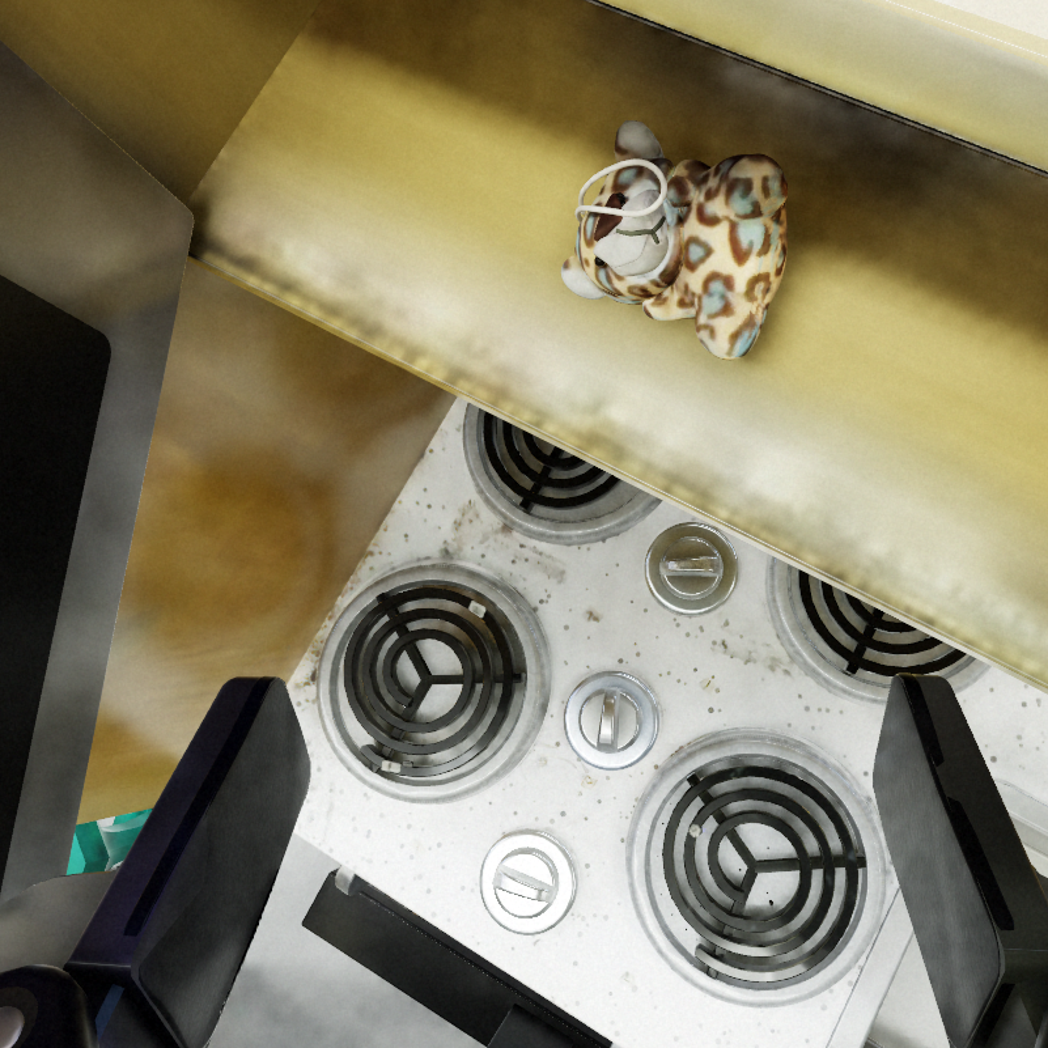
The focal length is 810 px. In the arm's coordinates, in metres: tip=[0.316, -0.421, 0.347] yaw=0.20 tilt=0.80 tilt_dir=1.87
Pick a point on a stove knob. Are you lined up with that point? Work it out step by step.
Stove knob: pixel (533, 889)
Going straight down, the gripper lands at: (683, 677)
Gap right in the picture ≈ -0.079 m
Gap up in the picture ≈ -0.106 m
Picture right, in the arm's axes = (cos(yaw), sin(yaw)) = (cos(0.20), sin(0.20)) = (0.980, 0.199)
Picture up, in the arm's axes = (-sin(yaw), cos(yaw)) = (-0.199, 0.980)
Move = gap right * picture right + gap up * picture up = -0.079 * (0.980, 0.199) + (-0.106) * (-0.199, 0.980) = (-0.056, -0.120) m
Target = tip + move = (0.316, -0.421) + (-0.056, -0.120) = (0.260, -0.541) m
Distance to move = sqrt((-0.056)^2 + (-0.120)^2) = 0.132 m
Lined up (within 0.02 m)? 0.132 >= 0.02, so no
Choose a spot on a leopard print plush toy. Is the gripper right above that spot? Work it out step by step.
Leopard print plush toy: pixel (729, 258)
Going straight down, the gripper lands at: (683, 677)
Gap right in the picture ≈ 0.023 m
Gap up in the picture ≈ 0.105 m
Picture right, in the arm's axes = (cos(yaw), sin(yaw)) = (cos(0.20), sin(0.20)) = (0.980, 0.199)
Picture up, in the arm's axes = (-sin(yaw), cos(yaw)) = (-0.199, 0.980)
Move = gap right * picture right + gap up * picture up = 0.023 * (0.980, 0.199) + 0.105 * (-0.199, 0.980) = (0.002, 0.107) m
Target = tip + move = (0.316, -0.421) + (0.002, 0.107) = (0.318, -0.314) m
Distance to move = sqrt(0.002^2 + 0.107^2) = 0.107 m
Lined up (within 0.02 m)? 0.107 >= 0.02, so no
